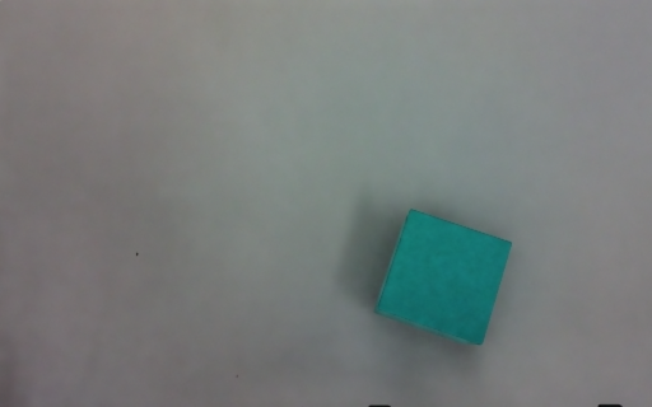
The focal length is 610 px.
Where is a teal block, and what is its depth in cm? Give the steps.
Location: (446, 295)
Opposite edges: (389, 261), (496, 295)
Size in pixels = sqrt((496 - 389)**2 + (295 - 261)**2) = 112 px
True size ~ 4.1 cm
Distance from the camera = focal length * true size / size in pixels = 610 * 4.1 / 112 = 22.3 cm
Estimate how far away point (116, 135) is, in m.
0.28
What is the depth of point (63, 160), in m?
0.28
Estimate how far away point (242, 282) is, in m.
0.27
